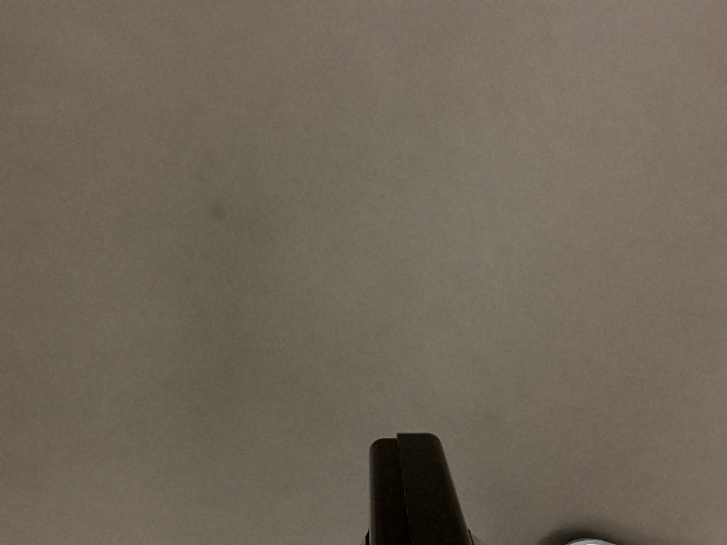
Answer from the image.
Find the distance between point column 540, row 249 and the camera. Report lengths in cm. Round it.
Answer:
~22 centimetres
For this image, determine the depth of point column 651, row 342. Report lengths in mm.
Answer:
~239 millimetres
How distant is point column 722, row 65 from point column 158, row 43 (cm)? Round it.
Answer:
~18 centimetres
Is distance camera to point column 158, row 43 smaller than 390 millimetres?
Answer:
Yes
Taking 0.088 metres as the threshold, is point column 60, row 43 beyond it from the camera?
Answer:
Yes
